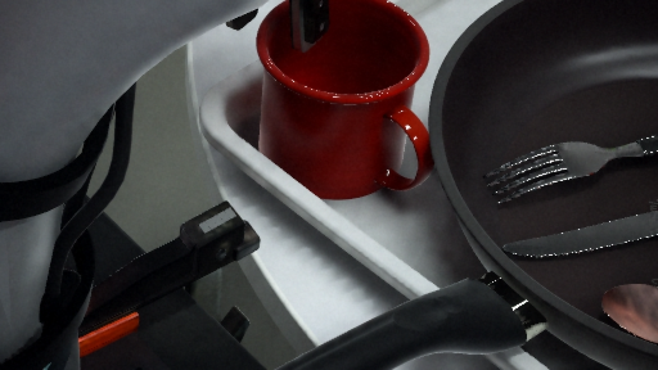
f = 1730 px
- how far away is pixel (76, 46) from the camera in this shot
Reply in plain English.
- Roughly 40.7 cm.
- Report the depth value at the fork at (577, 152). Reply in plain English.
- Depth: 95.2 cm.
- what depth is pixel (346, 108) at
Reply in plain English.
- Depth: 89.1 cm.
